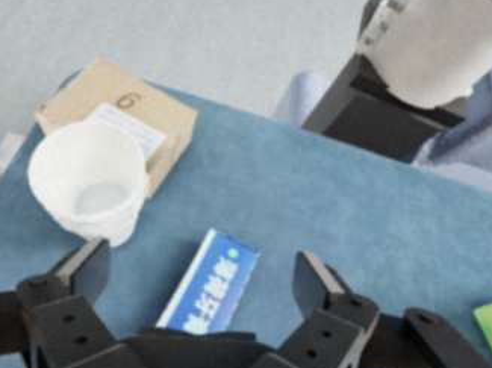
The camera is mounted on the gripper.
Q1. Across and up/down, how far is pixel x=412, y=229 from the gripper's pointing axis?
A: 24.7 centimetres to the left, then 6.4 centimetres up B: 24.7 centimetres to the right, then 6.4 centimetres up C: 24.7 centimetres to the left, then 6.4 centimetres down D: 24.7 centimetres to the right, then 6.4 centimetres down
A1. D: 24.7 centimetres to the right, then 6.4 centimetres down

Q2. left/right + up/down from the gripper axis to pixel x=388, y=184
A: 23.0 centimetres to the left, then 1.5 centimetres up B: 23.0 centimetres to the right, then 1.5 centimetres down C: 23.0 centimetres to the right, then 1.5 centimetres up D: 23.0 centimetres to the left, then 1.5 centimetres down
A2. B: 23.0 centimetres to the right, then 1.5 centimetres down

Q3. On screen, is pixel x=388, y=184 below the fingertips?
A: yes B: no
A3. B: no

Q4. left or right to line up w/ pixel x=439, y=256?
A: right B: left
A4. A: right

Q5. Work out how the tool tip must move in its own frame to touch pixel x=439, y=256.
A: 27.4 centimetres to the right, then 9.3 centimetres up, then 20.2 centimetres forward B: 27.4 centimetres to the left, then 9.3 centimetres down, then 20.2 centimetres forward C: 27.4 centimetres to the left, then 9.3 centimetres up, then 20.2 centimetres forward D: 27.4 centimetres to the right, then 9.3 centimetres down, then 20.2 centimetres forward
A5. D: 27.4 centimetres to the right, then 9.3 centimetres down, then 20.2 centimetres forward

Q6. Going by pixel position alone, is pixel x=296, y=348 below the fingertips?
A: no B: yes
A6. B: yes

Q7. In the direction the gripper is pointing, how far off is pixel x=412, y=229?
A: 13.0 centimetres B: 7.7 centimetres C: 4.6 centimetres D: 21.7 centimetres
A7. D: 21.7 centimetres

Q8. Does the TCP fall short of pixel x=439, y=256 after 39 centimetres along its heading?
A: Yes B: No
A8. B: No

